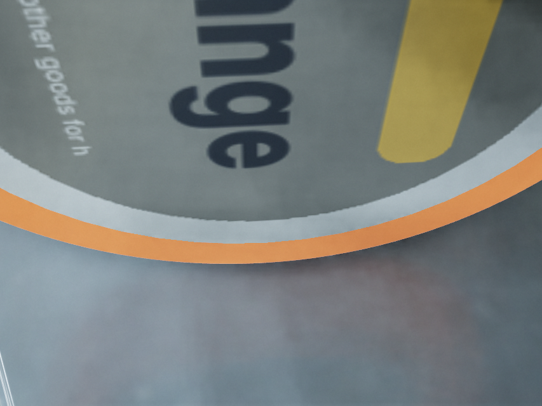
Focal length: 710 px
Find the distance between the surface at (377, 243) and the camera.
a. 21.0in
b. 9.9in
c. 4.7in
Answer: c.
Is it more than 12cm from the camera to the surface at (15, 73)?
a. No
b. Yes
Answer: a.
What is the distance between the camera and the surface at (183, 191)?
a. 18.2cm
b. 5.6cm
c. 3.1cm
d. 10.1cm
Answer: d.
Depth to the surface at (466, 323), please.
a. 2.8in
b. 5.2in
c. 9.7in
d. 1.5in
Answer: b.
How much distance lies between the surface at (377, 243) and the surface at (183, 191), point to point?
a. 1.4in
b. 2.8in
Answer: a.
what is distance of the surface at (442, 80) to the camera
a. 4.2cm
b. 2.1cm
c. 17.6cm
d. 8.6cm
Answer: d.
